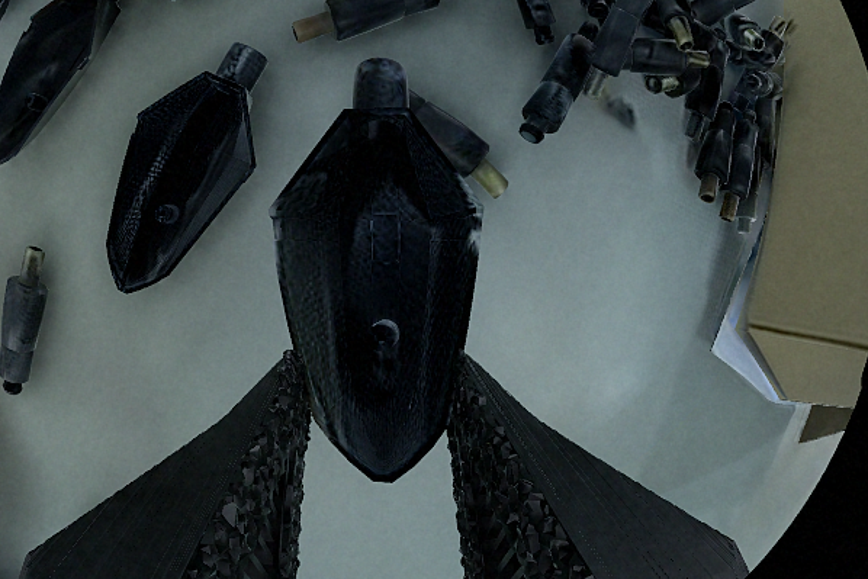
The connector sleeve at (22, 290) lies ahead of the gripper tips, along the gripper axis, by 3.2 cm.
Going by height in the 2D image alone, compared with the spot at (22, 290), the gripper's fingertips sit lower.
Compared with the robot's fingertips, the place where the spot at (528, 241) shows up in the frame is higher.
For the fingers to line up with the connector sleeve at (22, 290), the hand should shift 14.3 cm to the left.
